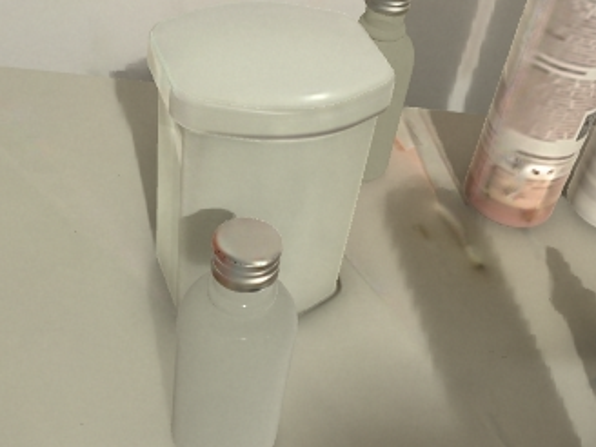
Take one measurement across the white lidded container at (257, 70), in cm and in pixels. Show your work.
Physical size ≈ 8.3 cm
Opposite edges: (151, 70), (394, 70)
Size in the image = 394 − 151 = 243 px
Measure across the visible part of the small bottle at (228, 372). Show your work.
Physical size ≈ 3.6 cm
Opposite edges: (174, 367), (287, 379)
Size in the image = √((287 − 174)² + (379 − 367)²) = 114 px
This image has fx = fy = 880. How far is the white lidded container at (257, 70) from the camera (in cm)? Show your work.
Depth = focal length × physical size / size in the image = 880 × 8.3 / 243 = 30.1 cm
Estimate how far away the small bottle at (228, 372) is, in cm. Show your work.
Depth = focal length × physical size / size in the image = 880 × 3.6 / 114 = 27.8 cm
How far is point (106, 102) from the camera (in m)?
0.441
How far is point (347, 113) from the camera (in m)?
0.295
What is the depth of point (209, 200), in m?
0.308
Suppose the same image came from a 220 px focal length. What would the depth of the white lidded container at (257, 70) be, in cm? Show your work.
Depth = focal length × physical size / size in the image = 220 × 8.3 / 243 = 7.5 cm
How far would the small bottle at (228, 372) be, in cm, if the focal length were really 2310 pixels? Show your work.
Depth = focal length × physical size / size in the image = 2310 × 3.6 / 114 = 72.9 cm
